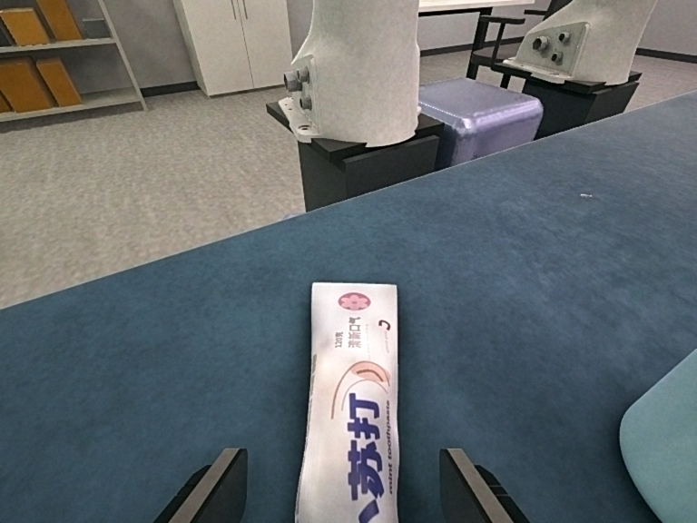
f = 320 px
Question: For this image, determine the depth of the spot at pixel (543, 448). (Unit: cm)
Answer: About 14.1 cm.

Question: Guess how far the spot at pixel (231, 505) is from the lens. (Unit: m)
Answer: About 0.096 m.

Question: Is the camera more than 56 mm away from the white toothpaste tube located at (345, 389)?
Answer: Yep.

